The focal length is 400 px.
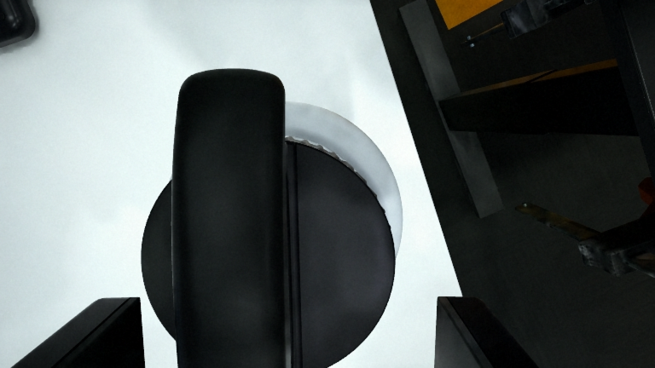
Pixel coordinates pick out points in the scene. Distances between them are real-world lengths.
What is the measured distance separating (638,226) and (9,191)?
0.534 meters

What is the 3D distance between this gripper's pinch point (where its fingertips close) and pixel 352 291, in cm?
3.8

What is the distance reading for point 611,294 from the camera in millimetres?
1138

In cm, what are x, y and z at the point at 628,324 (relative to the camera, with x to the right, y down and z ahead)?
(87.4, 40.9, 115.4)

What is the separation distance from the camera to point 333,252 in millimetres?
106

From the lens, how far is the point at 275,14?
1.054 feet

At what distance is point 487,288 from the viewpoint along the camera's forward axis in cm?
113.2

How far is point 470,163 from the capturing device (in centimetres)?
99.8

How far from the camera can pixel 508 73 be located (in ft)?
3.398

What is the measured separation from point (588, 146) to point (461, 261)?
457mm

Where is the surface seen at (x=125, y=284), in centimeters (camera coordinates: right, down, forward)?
(-18.2, 9.0, 35.9)

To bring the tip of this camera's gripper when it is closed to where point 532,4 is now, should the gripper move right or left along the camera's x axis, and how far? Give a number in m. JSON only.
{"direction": "right", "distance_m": 0.151}

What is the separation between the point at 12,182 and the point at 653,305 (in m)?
1.493

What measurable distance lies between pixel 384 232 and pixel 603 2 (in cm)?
25.2

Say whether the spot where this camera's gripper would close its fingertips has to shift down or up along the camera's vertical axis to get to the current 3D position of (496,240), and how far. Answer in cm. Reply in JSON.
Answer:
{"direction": "down", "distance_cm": 13.0}

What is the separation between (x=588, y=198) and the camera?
1.092 meters

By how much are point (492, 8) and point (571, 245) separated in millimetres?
682

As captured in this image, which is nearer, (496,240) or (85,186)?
(85,186)

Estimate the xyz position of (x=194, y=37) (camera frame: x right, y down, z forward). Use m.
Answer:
(-0.108, -0.119, 0.324)

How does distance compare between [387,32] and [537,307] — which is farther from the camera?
[537,307]

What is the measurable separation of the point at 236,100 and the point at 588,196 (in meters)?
1.261

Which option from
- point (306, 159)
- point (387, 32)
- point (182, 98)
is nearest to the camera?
point (182, 98)

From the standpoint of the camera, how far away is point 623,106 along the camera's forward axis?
0.394m

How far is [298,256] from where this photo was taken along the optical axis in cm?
10.6

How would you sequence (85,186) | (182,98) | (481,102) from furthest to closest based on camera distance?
(481,102)
(85,186)
(182,98)

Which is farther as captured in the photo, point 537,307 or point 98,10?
point 537,307

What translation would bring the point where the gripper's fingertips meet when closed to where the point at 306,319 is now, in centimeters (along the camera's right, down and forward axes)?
(0.1, 0.9, 3.6)
